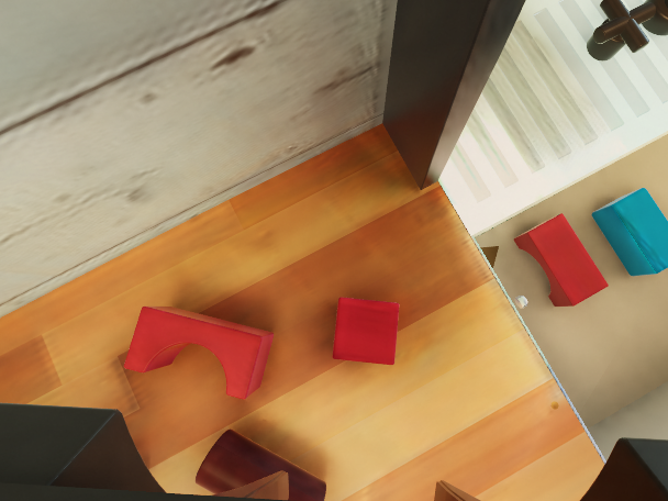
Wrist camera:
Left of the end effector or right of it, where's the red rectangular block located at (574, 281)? right
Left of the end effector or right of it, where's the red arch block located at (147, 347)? left
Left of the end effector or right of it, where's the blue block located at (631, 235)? right
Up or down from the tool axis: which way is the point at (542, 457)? down
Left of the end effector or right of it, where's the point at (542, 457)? right
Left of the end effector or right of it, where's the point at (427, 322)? right
